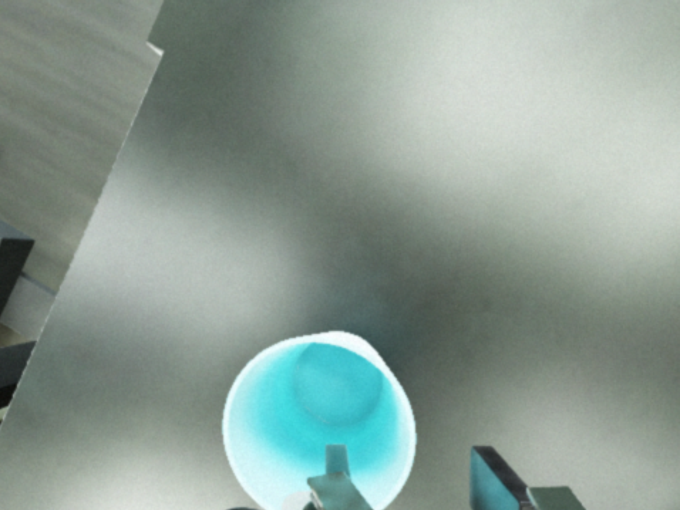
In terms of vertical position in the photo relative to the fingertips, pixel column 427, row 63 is further up.
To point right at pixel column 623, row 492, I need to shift 5.2 inches right and 2.0 inches down.
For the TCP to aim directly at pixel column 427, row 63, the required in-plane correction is 1.2 inches right and 7.0 inches up.
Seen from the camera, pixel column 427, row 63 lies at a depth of 10.0 inches.
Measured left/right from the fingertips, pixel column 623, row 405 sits 5.1 inches right.
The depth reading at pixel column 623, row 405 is 9.7 inches.
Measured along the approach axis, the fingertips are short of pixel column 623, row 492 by 3.5 inches.
